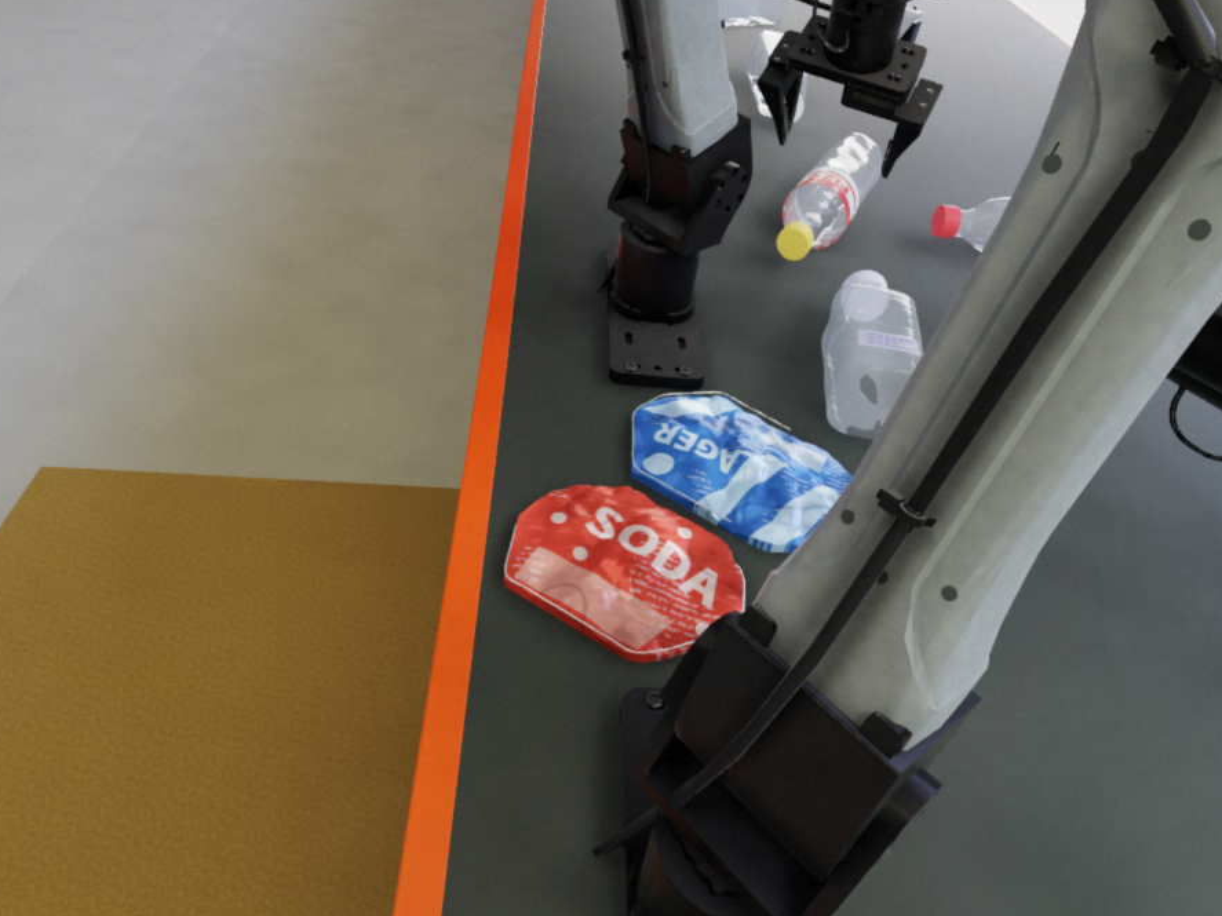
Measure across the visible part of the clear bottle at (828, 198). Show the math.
Real size ≈ 5.8 cm
Opposite edges: (804, 177), (851, 218)
Size in pixels = √((851 - 804)² + (218 - 177)²) = 62 px
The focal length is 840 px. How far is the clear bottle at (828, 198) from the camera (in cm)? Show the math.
Depth = focal length × real size / size in pixels = 840 × 5.8 / 62 = 78.6 cm
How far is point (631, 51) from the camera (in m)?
0.507
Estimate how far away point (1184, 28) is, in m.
0.154
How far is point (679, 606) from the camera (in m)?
0.448
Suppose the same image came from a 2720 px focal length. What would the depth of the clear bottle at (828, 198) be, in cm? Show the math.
Depth = focal length × real size / size in pixels = 2720 × 5.8 / 62 = 254.5 cm
